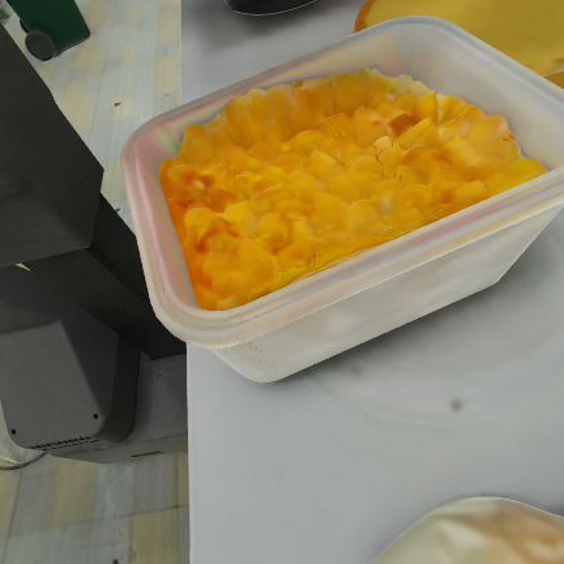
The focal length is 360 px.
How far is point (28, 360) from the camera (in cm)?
72.9
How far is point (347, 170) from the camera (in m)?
0.202
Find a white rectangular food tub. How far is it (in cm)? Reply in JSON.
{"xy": [454, 240], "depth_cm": 13.8}
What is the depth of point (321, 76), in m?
0.227
